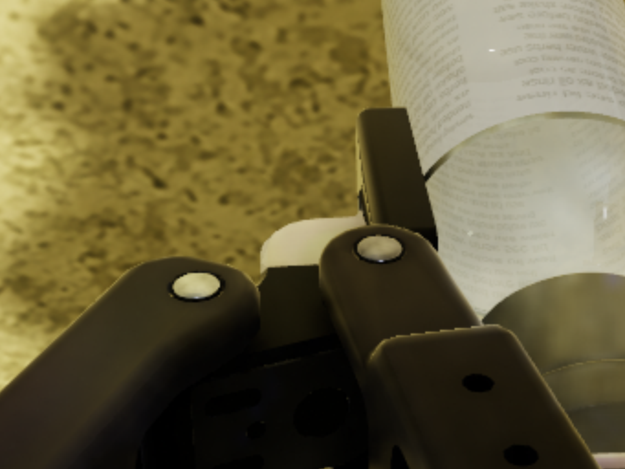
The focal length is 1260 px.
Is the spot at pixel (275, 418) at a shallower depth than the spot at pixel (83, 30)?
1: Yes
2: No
1
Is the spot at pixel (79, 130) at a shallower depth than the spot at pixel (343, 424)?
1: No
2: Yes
1
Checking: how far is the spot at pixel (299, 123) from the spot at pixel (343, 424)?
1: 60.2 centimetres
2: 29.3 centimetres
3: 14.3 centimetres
3
